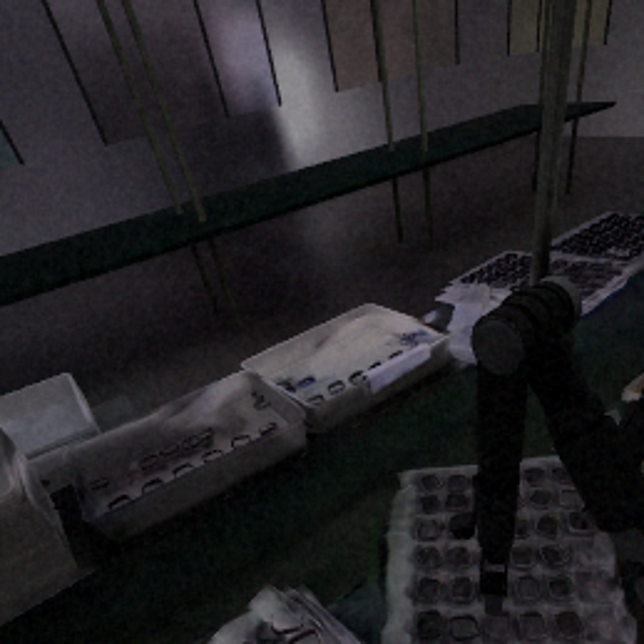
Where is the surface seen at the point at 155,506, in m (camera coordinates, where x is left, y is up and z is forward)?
(0.355, -0.418, 1.008)

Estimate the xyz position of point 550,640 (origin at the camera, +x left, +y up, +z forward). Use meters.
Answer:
(-0.347, -0.474, 0.559)

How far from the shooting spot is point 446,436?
1.105 m

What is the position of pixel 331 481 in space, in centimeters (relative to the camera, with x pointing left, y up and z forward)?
(-2.6, -38.1, 104.0)

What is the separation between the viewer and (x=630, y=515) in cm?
37.6

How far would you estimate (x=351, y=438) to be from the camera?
46.33 inches

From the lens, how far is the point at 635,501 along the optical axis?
1.241ft

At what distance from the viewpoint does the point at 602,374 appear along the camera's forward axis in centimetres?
121.1

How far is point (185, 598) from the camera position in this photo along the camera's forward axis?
810 millimetres

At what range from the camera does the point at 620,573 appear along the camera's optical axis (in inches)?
24.67

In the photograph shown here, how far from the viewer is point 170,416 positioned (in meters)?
1.322

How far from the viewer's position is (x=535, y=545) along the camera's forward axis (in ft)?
2.388
